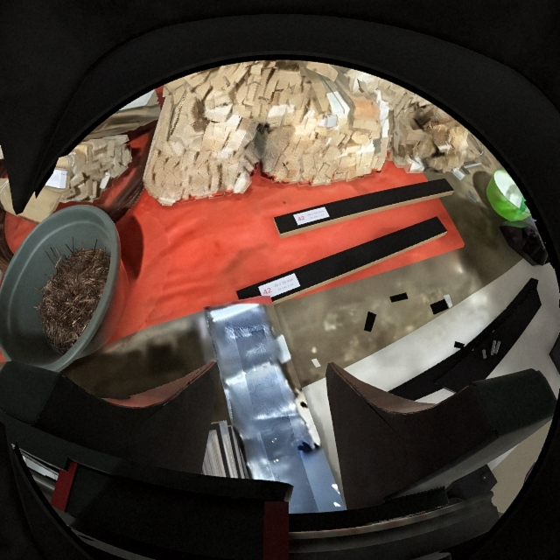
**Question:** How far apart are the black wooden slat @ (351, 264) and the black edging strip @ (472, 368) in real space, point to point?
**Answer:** 27.9 cm

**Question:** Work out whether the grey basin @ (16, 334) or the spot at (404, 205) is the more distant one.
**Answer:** the spot at (404, 205)

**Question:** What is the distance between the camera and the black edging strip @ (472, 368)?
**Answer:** 37.1 cm

